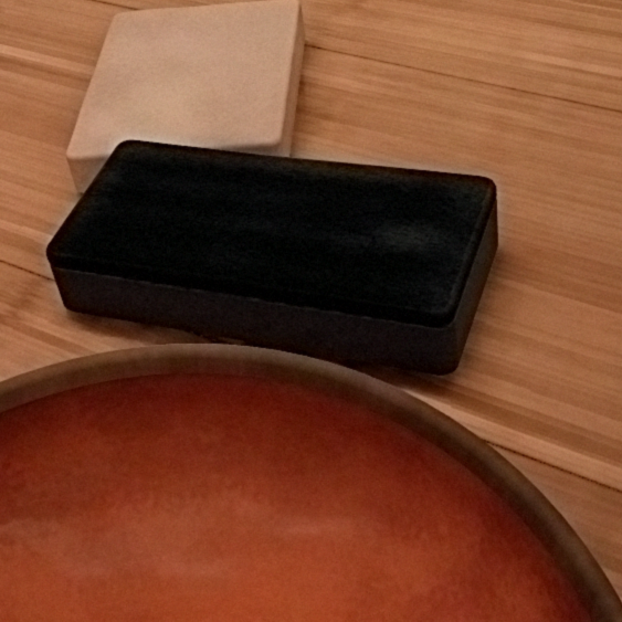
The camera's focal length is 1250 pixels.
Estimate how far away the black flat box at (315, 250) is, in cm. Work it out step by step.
Real span ≈ 13.3 cm
Opposite edges: (72, 208), (487, 280)
Span in the image = √((487 - 72)² + (280 - 208)²) = 421 px
Depth = focal length × real span / span in the image = 1250 × 13.3 / 421 = 39.5 cm
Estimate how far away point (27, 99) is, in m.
0.509
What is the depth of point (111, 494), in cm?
32.1
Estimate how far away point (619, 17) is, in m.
0.481
